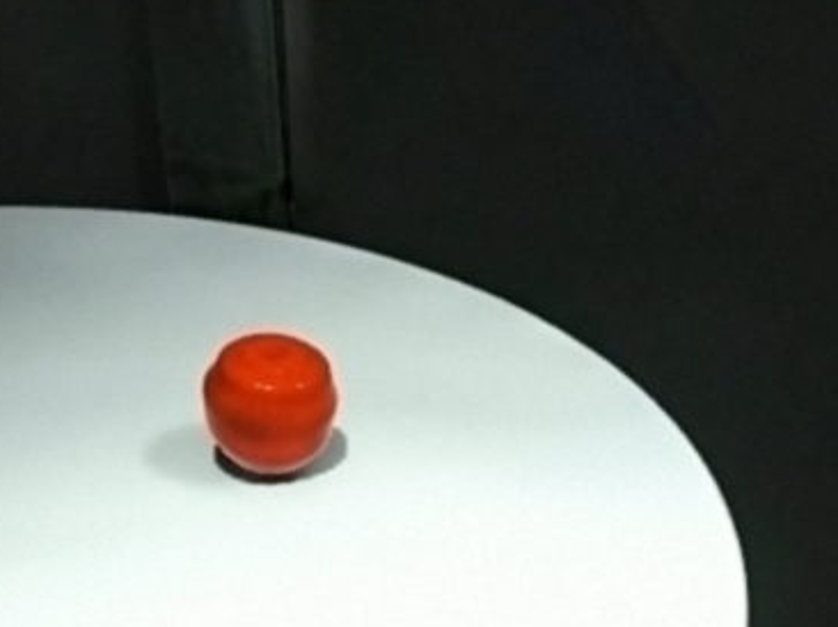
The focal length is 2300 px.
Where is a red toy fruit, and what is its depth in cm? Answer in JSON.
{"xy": [264, 401], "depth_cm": 127.9}
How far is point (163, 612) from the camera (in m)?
1.201
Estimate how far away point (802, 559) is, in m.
2.039
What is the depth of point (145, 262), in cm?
157.4
